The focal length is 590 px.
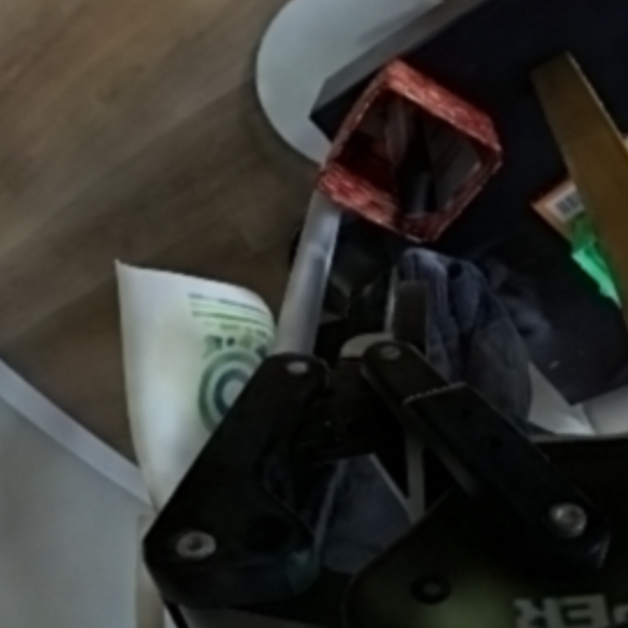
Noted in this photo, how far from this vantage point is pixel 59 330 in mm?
1670

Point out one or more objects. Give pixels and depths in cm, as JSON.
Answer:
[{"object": "red container", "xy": [348, 144], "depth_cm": 58.8}]

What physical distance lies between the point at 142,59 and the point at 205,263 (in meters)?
0.495

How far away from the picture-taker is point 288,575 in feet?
0.243

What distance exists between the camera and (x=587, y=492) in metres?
0.079

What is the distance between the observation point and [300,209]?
3.885 feet

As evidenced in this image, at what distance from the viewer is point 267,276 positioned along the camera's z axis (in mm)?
1342

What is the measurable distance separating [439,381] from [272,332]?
0.483 metres

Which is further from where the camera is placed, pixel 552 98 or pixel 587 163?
pixel 552 98

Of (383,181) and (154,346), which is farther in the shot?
(383,181)

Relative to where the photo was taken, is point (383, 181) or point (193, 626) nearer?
point (193, 626)

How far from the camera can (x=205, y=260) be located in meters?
1.341

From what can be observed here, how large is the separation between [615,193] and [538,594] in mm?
315

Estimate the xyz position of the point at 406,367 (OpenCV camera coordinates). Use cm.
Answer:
(1.8, 1.0, 11.2)

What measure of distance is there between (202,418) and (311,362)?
365mm

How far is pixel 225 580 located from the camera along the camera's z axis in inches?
2.87

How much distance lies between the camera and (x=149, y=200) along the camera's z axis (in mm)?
1241

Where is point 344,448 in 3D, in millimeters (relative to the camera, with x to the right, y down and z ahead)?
(6, 28, 121)
